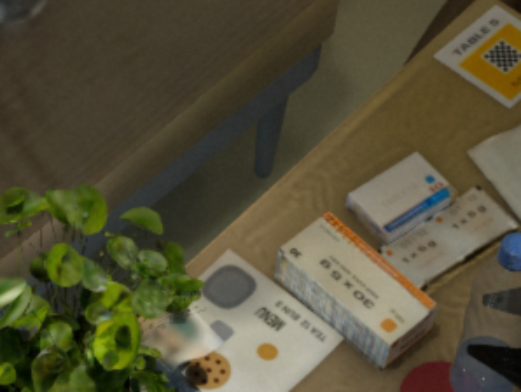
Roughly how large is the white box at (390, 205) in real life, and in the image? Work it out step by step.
Actual size ~ 10.5 cm
Edges: (362, 224), (440, 174)
Size in the image = sqrt((440 - 362)**2 + (224 - 174)**2) = 93 px
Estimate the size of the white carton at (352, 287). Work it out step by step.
Actual size ~ 17.3 cm
Edges: (295, 236), (416, 344)
Size in the image = sqrt((416 - 295)**2 + (344 - 236)**2) = 162 px
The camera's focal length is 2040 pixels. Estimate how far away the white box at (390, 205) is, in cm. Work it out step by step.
Distance from the camera = focal length * actual size / size in the image = 2040 * 10.5 / 93 = 230.3 cm
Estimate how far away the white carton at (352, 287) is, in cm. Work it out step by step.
Distance from the camera = focal length * actual size / size in the image = 2040 * 17.3 / 162 = 217.9 cm
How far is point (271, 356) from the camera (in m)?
2.17
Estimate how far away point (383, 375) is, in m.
2.16
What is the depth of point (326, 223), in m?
2.19
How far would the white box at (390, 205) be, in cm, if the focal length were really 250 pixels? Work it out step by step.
Distance from the camera = focal length * actual size / size in the image = 250 * 10.5 / 93 = 28.2 cm
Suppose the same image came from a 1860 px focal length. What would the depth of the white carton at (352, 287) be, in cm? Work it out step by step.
Distance from the camera = focal length * actual size / size in the image = 1860 * 17.3 / 162 = 198.6 cm
